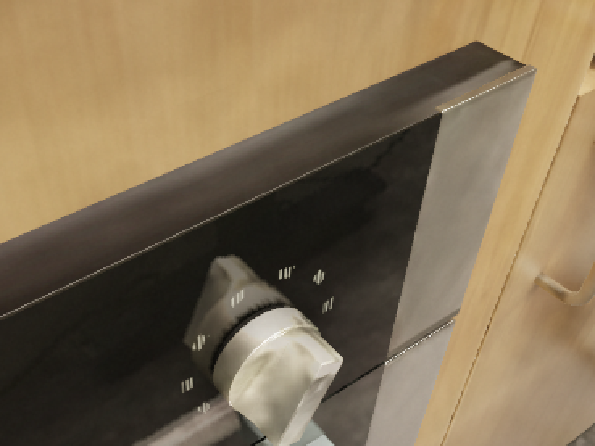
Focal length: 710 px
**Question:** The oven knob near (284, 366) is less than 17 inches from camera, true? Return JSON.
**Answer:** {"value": true}

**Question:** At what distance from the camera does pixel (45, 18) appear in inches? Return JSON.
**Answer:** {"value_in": 6.0}

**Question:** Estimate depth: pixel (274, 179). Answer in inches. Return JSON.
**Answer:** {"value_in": 7.8}

